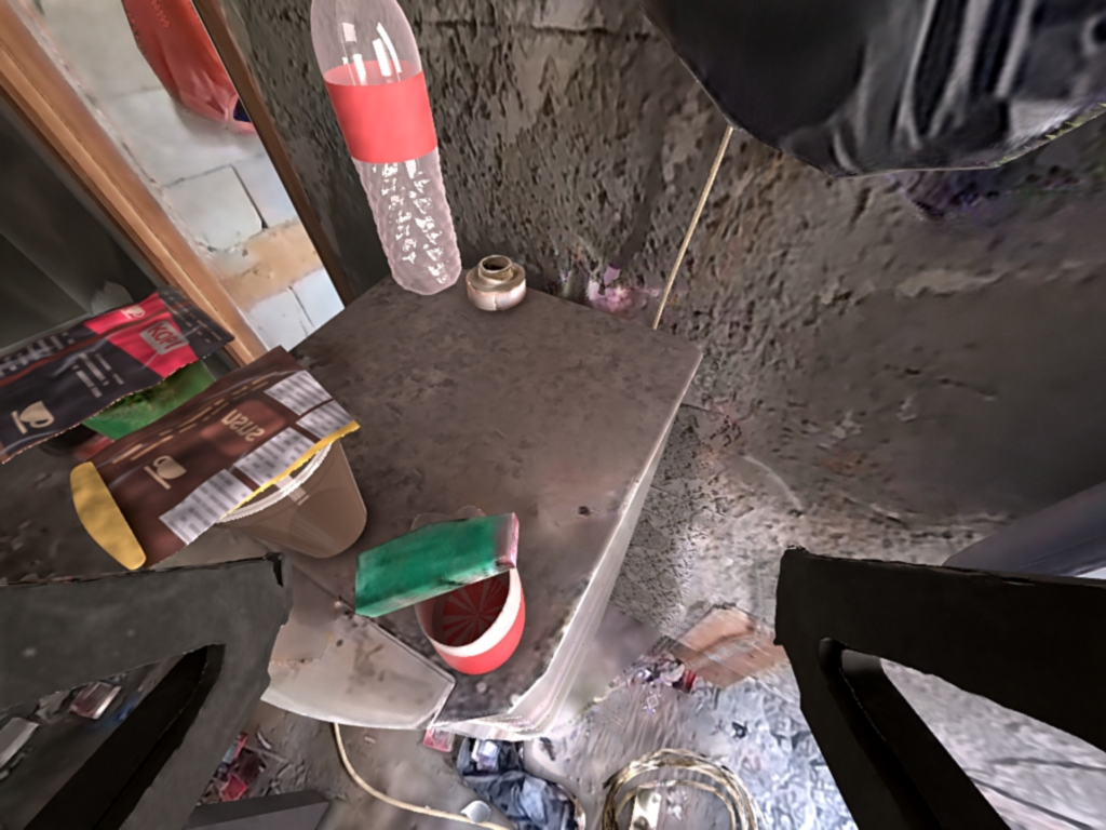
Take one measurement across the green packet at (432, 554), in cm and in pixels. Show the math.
Real span ≈ 2.4 cm
Endpoints: (422, 526), (445, 592)
Apparent span = √((445 − 422)² + (592 − 526)²) = 70 px
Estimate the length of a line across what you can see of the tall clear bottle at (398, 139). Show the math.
Real span ≈ 6.3 cm
Endpoints: (350, 153), (435, 129)
Apparent span = √((435 − 350)² + (153 − 129)²) = 88 px
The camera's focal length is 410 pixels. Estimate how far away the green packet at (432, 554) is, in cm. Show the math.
Depth = focal length × real span / apparent span = 410 × 2.4 / 70 = 14.1 cm
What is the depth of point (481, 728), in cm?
32.0
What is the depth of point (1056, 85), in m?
0.157
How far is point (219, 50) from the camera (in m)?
0.487
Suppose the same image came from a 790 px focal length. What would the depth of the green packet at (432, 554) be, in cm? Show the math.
Depth = focal length × real span / apparent span = 790 × 2.4 / 70 = 27.1 cm
